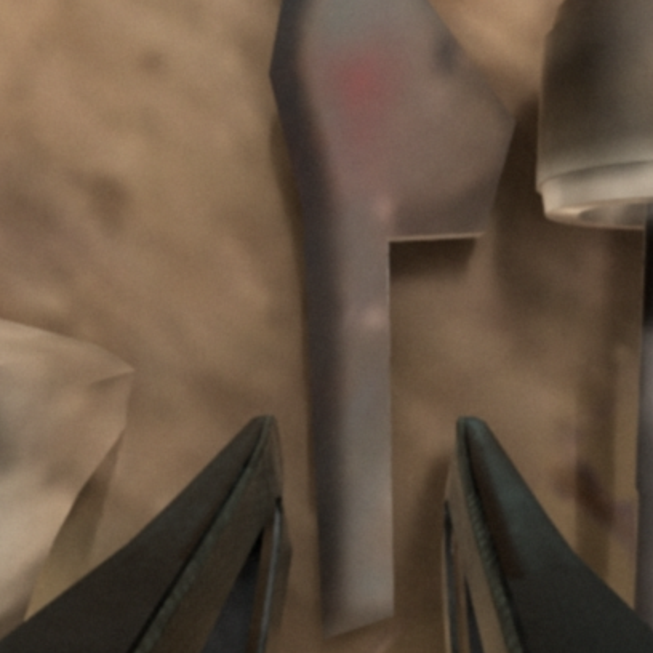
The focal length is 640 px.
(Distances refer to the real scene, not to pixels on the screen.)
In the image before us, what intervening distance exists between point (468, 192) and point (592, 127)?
0.079ft

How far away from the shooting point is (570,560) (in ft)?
0.20

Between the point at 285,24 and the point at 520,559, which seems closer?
the point at 520,559

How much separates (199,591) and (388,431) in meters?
0.04

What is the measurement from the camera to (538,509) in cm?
7.1

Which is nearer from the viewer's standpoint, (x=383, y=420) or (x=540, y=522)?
(x=540, y=522)

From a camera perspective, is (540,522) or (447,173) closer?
(540,522)

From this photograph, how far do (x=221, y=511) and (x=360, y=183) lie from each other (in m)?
0.05

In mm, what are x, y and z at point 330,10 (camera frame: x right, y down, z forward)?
(1, -48, 96)

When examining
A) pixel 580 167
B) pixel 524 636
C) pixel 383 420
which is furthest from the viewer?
pixel 383 420

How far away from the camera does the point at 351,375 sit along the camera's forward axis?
102mm

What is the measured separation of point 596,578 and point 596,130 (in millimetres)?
52

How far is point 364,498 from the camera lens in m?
0.10

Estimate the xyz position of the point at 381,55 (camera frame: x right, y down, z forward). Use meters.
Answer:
(0.009, -0.042, 0.096)

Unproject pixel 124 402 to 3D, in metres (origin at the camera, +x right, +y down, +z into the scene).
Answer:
(-0.034, 0.013, 0.115)

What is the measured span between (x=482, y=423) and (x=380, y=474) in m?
0.02

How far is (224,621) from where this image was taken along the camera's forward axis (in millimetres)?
89

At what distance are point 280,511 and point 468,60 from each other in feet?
0.24

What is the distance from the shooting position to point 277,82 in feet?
0.32

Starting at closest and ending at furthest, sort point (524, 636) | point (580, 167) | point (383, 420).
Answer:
point (524, 636) → point (580, 167) → point (383, 420)

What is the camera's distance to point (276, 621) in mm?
93

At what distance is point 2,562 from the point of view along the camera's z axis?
0.09 metres

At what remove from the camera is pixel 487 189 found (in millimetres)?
97
